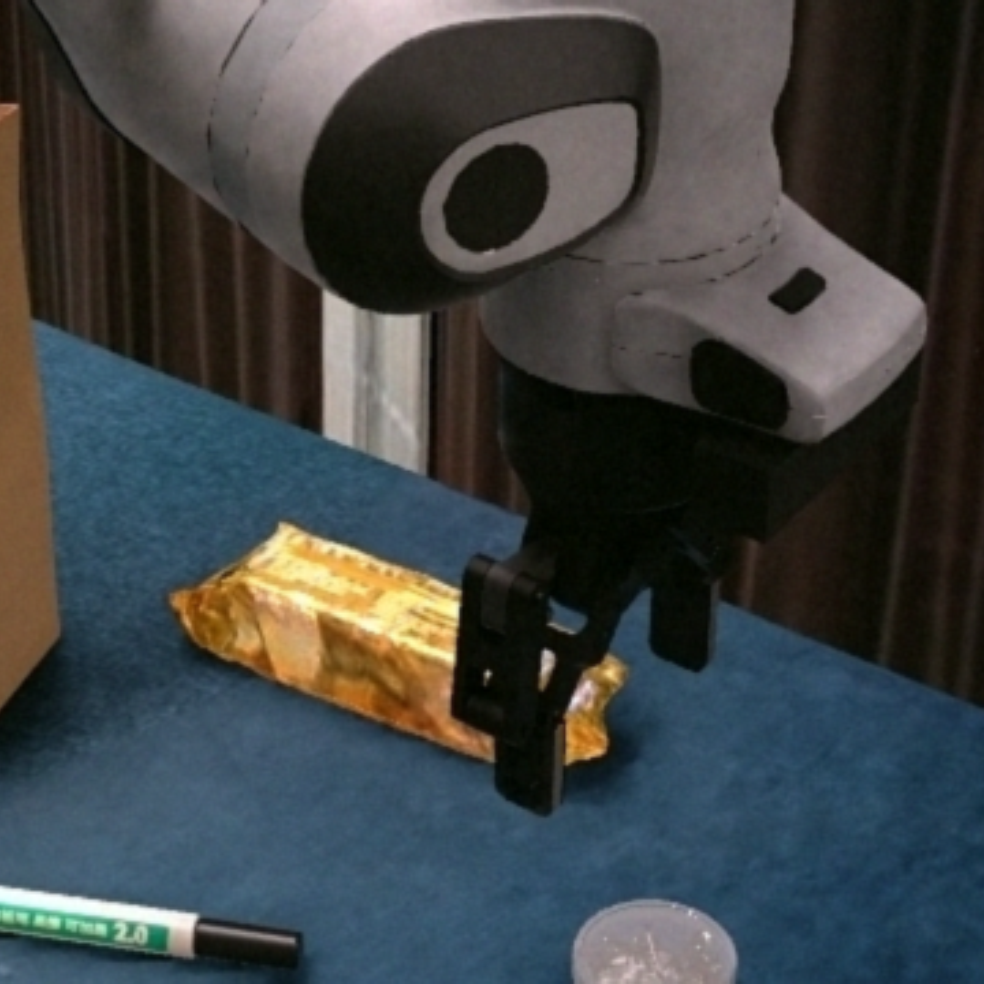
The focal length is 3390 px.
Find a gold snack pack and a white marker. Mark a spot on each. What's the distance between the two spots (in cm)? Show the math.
Gold snack pack: pixel (353, 613), depth: about 134.9 cm
White marker: pixel (107, 925), depth: about 125.3 cm
Gap across the image: about 14.7 cm
Depth gap = 134.9 - 125.3 = 9.6 cm
Total distance = sqrt(gap across the image^2 + depth gap^2) = sqrt(14.7^2 + 9.6^2) = 17.6 cm
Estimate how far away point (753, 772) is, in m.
1.33
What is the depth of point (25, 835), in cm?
131.7
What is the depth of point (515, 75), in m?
0.89
